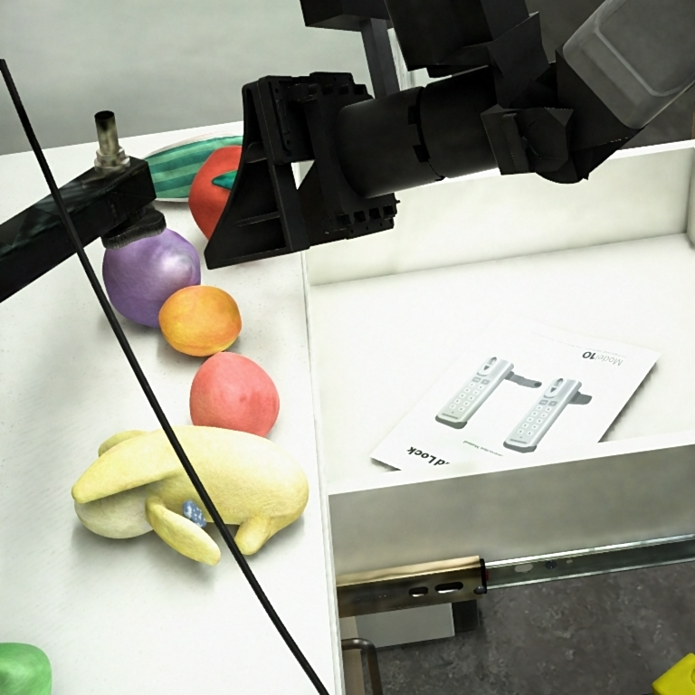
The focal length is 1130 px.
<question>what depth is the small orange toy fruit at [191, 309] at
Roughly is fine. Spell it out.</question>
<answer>seventy-three centimetres</answer>
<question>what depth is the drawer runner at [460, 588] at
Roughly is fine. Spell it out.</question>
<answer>seventy-eight centimetres</answer>
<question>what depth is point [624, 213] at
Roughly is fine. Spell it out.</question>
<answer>one hundred seven centimetres</answer>
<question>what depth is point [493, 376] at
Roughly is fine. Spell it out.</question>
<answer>ninety-four centimetres</answer>
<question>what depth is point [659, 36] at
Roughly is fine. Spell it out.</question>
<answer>fifty-two centimetres</answer>
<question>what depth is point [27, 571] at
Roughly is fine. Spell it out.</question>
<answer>sixty-one centimetres</answer>
